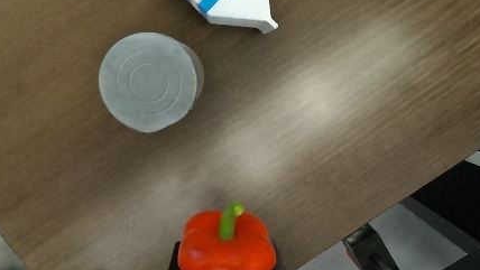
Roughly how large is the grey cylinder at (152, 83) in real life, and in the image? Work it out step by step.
True size ≈ 4.3 cm
Edge pixels: (104, 57), (193, 106)
Apparent size = √((193 - 104)² + (106 - 57)²) = 102 px
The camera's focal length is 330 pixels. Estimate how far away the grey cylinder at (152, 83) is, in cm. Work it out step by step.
Depth = focal length × true size / apparent size = 330 × 4.3 / 102 = 13.9 cm
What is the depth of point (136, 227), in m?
0.210
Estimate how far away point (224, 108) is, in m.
0.204
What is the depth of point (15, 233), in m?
0.209
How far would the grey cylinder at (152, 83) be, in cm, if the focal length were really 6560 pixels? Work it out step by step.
Depth = focal length × true size / apparent size = 6560 × 4.3 / 102 = 276.5 cm
